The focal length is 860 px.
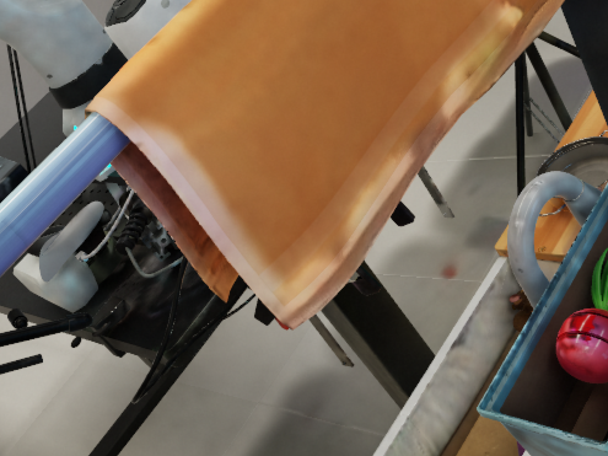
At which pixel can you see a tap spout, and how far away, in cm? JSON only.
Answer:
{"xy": [533, 286], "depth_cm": 66.1}

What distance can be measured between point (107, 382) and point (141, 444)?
34.2 cm

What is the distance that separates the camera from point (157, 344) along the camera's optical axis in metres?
0.957

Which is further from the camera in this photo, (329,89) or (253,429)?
(253,429)

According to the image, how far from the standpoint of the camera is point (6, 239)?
1.148ft

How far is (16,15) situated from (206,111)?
2.645ft

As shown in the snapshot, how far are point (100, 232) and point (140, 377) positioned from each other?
124.7 cm

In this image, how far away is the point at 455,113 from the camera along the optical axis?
20.75 inches

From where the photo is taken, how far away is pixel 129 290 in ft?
3.577

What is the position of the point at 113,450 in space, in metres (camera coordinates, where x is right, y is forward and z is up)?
(-0.461, 2.097, -0.538)

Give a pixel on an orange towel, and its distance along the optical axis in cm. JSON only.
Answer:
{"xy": [318, 68], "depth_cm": 44.2}

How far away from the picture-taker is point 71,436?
2.277 meters

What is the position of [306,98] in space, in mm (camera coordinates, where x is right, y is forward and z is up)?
(1, 438, 66)

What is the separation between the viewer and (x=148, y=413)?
215.4cm

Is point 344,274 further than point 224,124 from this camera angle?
Yes

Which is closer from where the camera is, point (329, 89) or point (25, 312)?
point (329, 89)

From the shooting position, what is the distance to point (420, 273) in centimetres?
197.8

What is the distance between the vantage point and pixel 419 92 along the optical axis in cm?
50.4

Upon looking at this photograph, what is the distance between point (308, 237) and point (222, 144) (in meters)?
0.075
